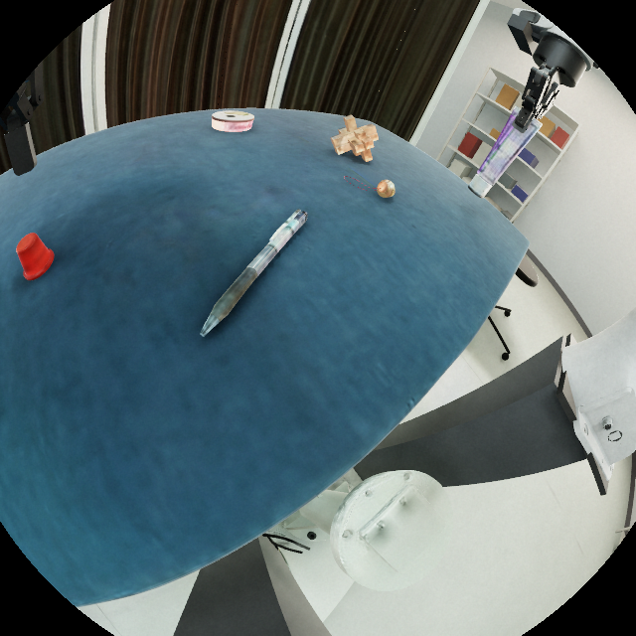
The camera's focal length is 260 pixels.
I need to know which is nearer the camera, the wooden burr puzzle seen at [364, 136] or the spot at [48, 293].
spot at [48, 293]
Checking: how far is the small red tapered cylinder seen at [31, 255] from my camera right now (mm)? Number only.
103
Estimate how far from the lens the spot at [192, 75] is. I need it in mm. Number only.
401
For the spot at [248, 389] and the spot at [444, 289], which is farther from the camera?
spot at [444, 289]
Which of the spot at [176, 490] or the spot at [432, 357] is the shorter distance from the camera?
spot at [176, 490]
Estimate how far from the lens the spot at [202, 556] is. I need it in mm. Number only.
75
I'm wondering how far the small red tapered cylinder seen at [31, 255] is from the spot at [248, 389]. I need it in mm. Number only.
196
